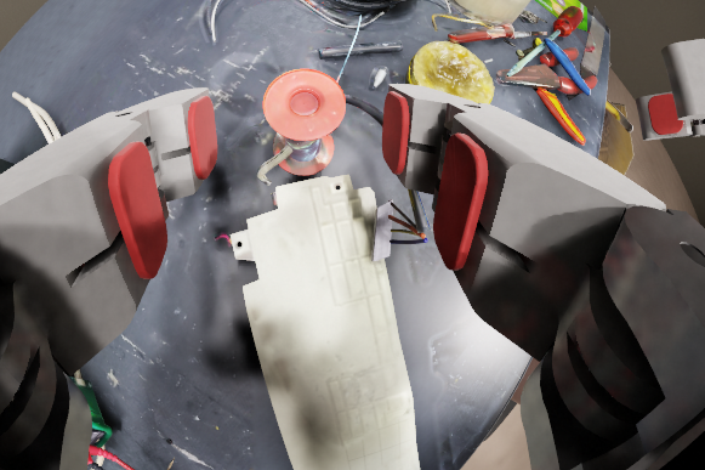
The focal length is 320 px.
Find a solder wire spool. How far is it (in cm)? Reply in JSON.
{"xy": [299, 106], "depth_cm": 16.4}
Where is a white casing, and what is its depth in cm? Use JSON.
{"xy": [341, 290], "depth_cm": 19.0}
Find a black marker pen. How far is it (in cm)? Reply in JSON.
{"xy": [388, 49], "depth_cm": 24.0}
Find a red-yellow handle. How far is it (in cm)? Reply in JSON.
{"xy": [574, 131], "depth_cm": 23.5}
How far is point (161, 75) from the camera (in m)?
0.235
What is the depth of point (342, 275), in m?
0.192
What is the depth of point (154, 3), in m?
0.252
